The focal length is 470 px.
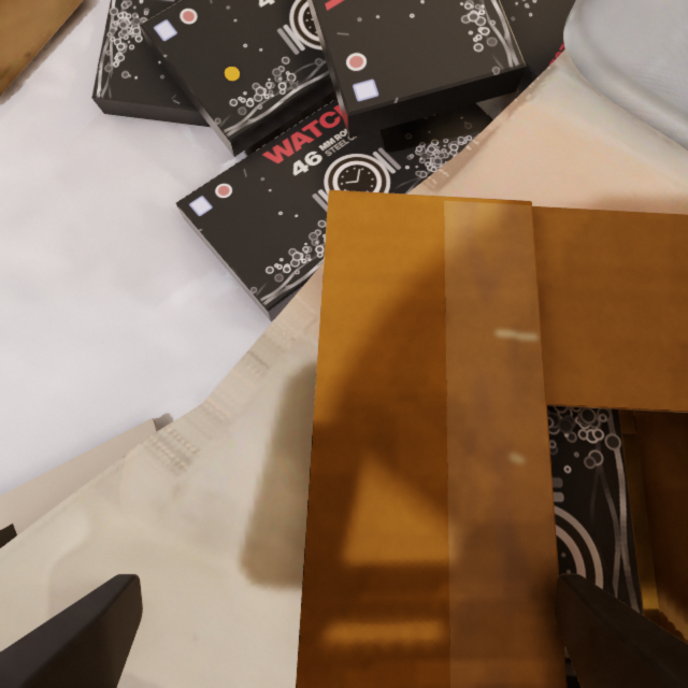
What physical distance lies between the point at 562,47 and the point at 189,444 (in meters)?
0.293

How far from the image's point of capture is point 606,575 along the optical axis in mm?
135

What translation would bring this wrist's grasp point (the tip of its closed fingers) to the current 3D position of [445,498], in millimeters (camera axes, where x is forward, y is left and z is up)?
(9, -22, 17)

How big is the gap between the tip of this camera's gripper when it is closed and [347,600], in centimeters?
0.4

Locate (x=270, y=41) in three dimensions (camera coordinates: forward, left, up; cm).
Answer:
(26.4, 4.2, 17.1)

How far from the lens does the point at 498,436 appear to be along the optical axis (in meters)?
0.111

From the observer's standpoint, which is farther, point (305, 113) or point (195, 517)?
point (305, 113)

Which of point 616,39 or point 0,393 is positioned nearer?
point 616,39

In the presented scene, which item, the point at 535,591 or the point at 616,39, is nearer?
the point at 535,591

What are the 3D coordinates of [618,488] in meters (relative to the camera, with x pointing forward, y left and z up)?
(0.142, -0.084, -0.044)

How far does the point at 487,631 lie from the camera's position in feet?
0.326

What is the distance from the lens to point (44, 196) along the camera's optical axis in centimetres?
27.3

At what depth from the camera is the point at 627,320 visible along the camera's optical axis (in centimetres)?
12.3

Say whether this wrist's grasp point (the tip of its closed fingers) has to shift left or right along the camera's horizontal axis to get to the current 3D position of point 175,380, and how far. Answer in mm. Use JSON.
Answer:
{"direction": "left", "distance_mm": 89}

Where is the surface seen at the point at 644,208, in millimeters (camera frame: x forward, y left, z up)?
(193, -124, 56)

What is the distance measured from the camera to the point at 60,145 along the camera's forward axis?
0.284 metres

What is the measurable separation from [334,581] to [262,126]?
0.243 metres

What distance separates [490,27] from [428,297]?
16.7 cm

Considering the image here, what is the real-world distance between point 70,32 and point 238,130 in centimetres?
16.1

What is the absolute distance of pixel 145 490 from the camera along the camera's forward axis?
159 millimetres

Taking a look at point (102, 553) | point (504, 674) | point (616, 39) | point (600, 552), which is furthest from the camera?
point (616, 39)

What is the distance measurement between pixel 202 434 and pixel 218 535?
0.034 m

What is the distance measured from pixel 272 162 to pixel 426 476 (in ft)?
0.708

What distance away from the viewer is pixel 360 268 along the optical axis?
0.123m

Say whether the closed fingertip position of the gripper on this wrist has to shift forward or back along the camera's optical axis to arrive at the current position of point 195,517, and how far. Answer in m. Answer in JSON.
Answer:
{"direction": "forward", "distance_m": 0.058}

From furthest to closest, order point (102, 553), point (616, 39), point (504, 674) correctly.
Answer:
point (616, 39) → point (102, 553) → point (504, 674)

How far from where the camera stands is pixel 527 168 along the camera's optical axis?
0.648 feet
